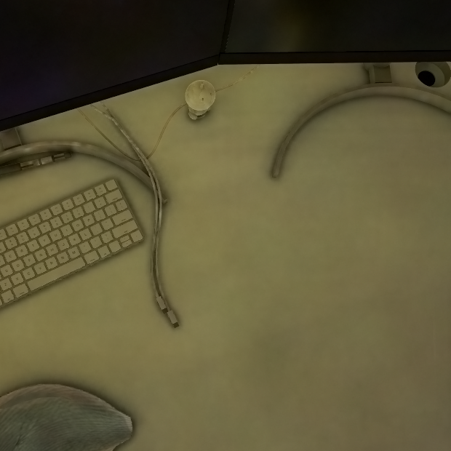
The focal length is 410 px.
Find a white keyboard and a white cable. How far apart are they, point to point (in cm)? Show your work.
White keyboard: at (28, 254), depth ≈ 64.4 cm
White cable: at (172, 316), depth ≈ 63.3 cm
Gap in the image plane ≈ 24.4 cm
Depth gap = 64.4 − 63.3 = 1.1 cm
Straight-line distance = √(gap in the image plane² + depth gap²) = √(24.4² + 1.1²) = 24.4 cm
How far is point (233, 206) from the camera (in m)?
0.676
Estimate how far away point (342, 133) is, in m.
0.707
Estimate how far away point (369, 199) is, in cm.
68.6
